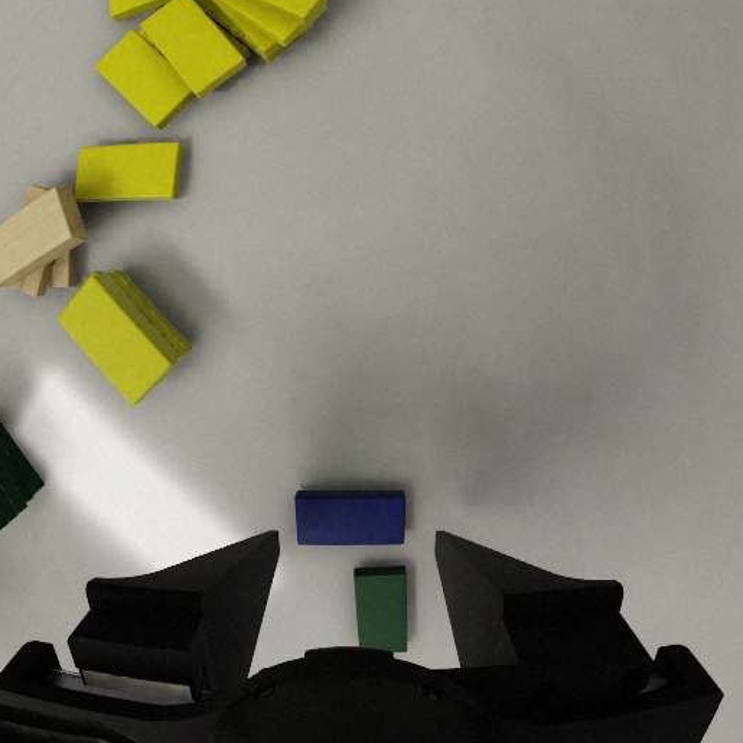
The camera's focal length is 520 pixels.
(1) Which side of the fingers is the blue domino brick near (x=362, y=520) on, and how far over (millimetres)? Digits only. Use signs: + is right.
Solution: 2
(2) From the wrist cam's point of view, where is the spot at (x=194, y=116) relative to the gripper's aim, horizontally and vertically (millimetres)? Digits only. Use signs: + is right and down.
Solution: (-61, -158)
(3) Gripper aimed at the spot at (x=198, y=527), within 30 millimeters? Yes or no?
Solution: no
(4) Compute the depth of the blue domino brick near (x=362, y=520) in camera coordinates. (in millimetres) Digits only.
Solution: 198
